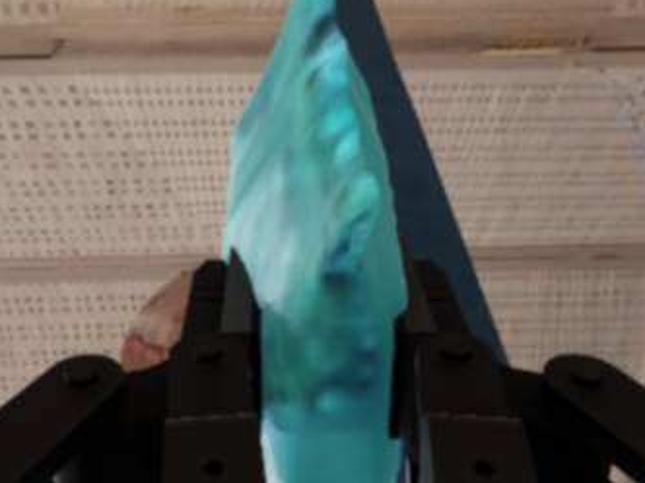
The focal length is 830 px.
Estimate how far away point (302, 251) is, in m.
0.132
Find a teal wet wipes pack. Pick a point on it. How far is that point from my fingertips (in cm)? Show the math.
Where the fingertips would meet: at (318, 293), depth ≈ 16.7 cm
Teal wet wipes pack: at (294, 142), depth ≈ 15.2 cm
Ahead = object depth − fingertip depth = 15.2 − 16.7 = -1.5 cm
Right of the fingertips ≈ -0.5 cm
Down from the fingertips ≈ -3.0 cm
Total distance = √(ahead² + right² + down²) = √((-1.5)² + (-0.5)² + (-3.0)²) = 3.4 cm
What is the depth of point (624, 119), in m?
0.915
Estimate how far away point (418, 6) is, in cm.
79.0
